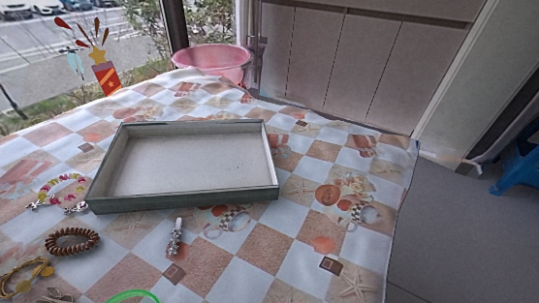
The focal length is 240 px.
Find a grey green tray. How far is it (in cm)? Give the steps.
Pixel: (218, 166)
Endpoints: (98, 169), (272, 155)
Span in the image = √((272 − 98)² + (169 − 155)²) = 175 px
True span ≈ 31.5 cm
Distance from the camera = focal length × true span ÷ span in the image = 240 × 31.5 ÷ 175 = 43.2 cm
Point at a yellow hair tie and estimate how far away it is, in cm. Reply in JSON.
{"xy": [20, 288], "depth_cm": 27.9}
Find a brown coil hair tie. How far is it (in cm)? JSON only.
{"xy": [92, 237], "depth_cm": 33.1}
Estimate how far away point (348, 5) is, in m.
1.29
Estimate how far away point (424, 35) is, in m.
1.22
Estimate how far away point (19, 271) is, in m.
0.31
